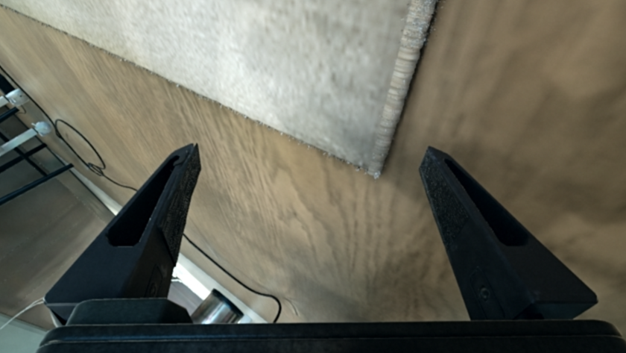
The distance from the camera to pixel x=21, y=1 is 33.4 cm.
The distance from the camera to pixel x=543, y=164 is 13.6 cm.
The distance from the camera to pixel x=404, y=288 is 28.9 cm.
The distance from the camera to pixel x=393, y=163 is 18.5 cm.
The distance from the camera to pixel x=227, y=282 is 101.3 cm.
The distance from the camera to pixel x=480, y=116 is 13.7 cm.
